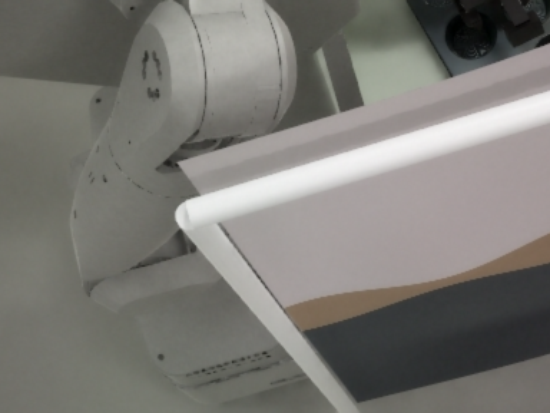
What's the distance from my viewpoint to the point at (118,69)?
1.70 m
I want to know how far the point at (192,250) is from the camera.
1.75 m
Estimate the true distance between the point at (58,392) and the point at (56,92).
0.55 m
